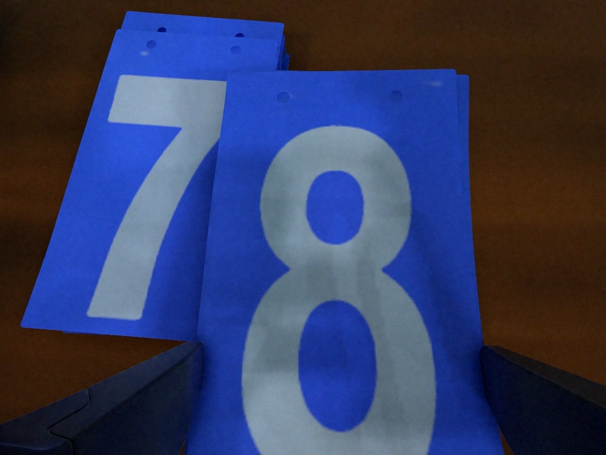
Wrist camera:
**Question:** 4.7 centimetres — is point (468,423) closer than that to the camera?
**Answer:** No

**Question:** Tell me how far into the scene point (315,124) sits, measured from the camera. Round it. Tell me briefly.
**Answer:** Depth: 13 centimetres.

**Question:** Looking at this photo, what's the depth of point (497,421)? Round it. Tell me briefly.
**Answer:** About 9 centimetres from the camera.

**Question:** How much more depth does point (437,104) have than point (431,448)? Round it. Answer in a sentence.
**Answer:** It's 4 centimetres deeper.

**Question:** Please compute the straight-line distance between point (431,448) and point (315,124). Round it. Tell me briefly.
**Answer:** Roughly 10 centimetres in a straight line.

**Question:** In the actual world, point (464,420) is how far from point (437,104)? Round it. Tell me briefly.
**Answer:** About 10 centimetres.

